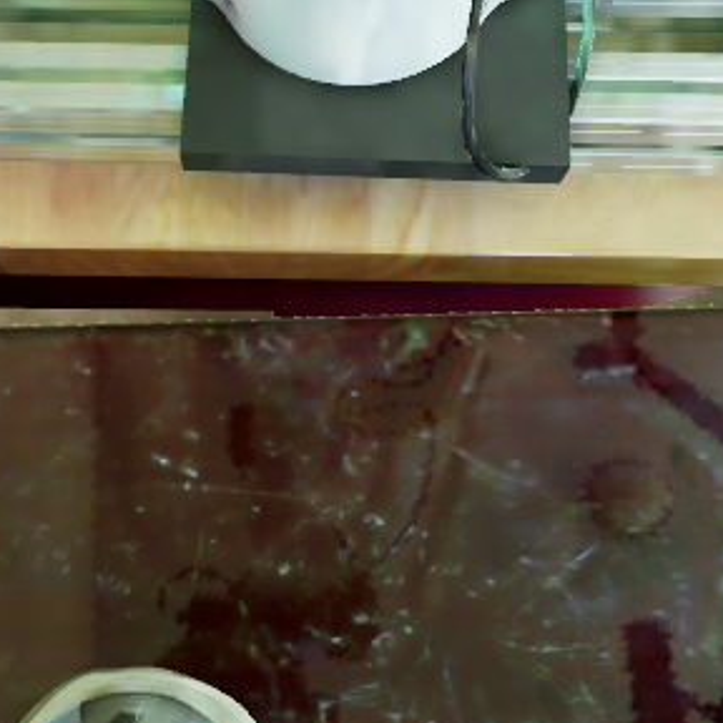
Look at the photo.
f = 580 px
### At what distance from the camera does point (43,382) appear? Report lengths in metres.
0.282

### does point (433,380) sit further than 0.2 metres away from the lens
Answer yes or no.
yes

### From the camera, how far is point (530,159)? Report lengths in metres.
0.334

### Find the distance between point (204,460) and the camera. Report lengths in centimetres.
27.7

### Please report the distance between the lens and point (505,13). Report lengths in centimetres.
36.7

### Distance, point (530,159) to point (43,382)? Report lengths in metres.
0.262

